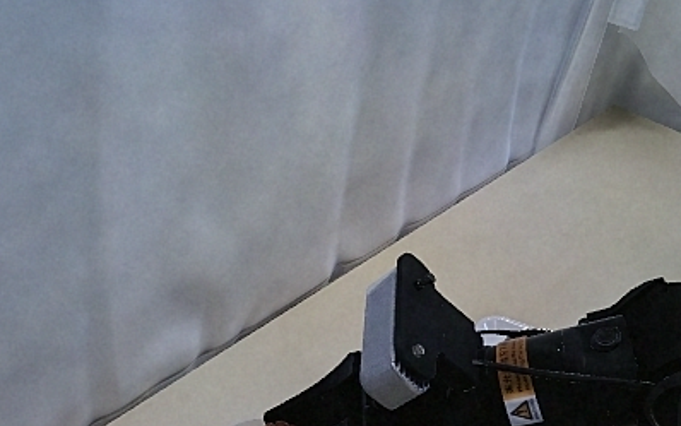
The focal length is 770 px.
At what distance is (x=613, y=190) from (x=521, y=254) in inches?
8.72

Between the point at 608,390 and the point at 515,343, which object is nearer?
the point at 608,390

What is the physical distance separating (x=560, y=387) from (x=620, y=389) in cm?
2.6

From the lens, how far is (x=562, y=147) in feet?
3.832

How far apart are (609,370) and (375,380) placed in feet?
0.372

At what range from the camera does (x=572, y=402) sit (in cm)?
37.3

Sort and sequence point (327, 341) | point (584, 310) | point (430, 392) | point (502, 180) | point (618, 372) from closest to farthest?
1. point (618, 372)
2. point (430, 392)
3. point (327, 341)
4. point (584, 310)
5. point (502, 180)

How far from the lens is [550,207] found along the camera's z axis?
3.405ft

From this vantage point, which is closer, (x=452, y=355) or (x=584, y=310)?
(x=452, y=355)

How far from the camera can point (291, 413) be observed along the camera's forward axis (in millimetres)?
456

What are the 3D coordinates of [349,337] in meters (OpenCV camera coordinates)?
(0.010, 0.132, 0.804)

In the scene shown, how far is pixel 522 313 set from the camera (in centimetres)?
86.4

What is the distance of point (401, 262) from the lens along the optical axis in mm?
390

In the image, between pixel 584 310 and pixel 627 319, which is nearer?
pixel 627 319

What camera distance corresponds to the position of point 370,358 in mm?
354

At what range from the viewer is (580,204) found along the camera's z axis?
3.451 ft

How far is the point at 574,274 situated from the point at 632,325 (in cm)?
55.8

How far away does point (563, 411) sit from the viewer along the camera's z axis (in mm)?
375

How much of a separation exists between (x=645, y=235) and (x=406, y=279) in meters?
0.722

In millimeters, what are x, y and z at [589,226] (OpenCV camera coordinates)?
(319, 19, 1012)

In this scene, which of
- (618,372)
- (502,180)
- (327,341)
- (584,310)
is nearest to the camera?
(618,372)

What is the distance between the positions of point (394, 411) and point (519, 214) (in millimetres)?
656

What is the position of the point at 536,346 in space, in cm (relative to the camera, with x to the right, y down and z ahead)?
(9.9, 6.8, 39.2)
